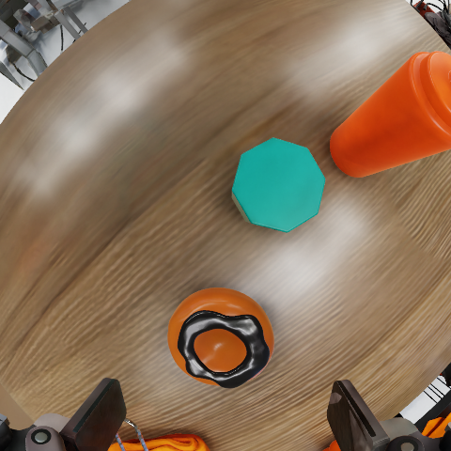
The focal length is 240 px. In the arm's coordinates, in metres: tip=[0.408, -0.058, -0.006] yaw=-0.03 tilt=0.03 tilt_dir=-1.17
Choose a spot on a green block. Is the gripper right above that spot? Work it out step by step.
Green block: at (276, 183)
Going straight down, the gripper lands at: (226, 355)
Error right in the picture ~ 0.021 m
Error up in the picture ~ 0.089 m
Picture right, in the arm's axes = (cos(yaw), sin(yaw)) = (cos(-0.03), sin(-0.03)) = (1.000, -0.030)
Picture up, in the arm's axes = (-sin(yaw), cos(yaw)) = (0.030, 1.000)
Move = error right * picture right + error up * picture up = 0.021 * (1.000, -0.030) + 0.089 * (0.030, 1.000) = (0.024, 0.088) m
Target = tip + move = (0.408, -0.058) + (0.024, 0.088) = (0.432, 0.030) m
Length of the move = sqrt(0.024**2 + 0.088**2) = 0.091 m
Lined up (within 0.02 m)? 0.091 >= 0.02, so no
